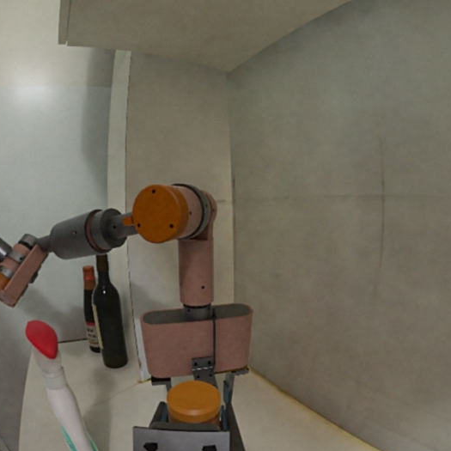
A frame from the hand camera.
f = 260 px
Which direction, up or down in its own view, must the hand go to point right at the white spray bottle at (71,434)?

Down

Does the end effector need a leftward or rightward shift to align with the white spray bottle at (71,434)?

Left

What's the approach-axis offset to the white spray bottle at (71,434) from the fingertips in centimeters?

About 11.2 cm

